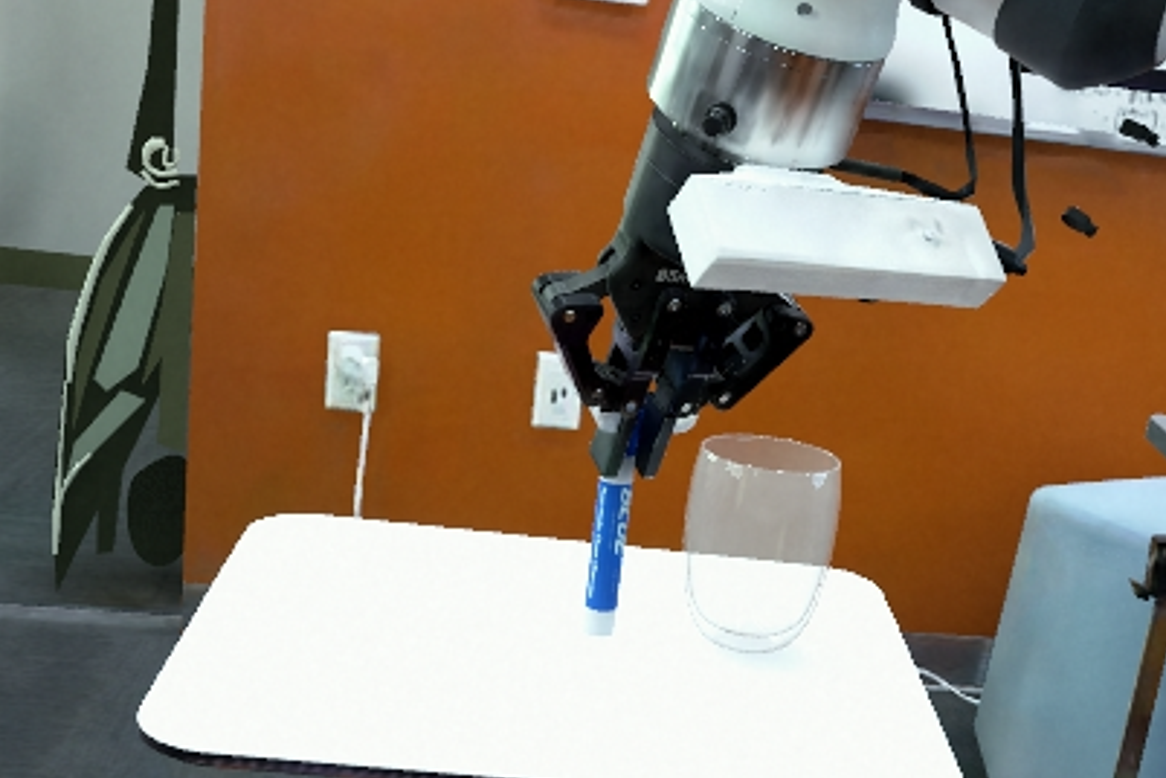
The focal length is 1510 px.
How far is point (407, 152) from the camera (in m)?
2.183
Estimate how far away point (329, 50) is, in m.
2.128
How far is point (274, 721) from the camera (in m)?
0.716
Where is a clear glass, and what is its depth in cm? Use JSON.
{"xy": [761, 521], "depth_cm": 82.9}
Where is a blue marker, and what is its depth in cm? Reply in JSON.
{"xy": [604, 544], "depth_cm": 72.6}
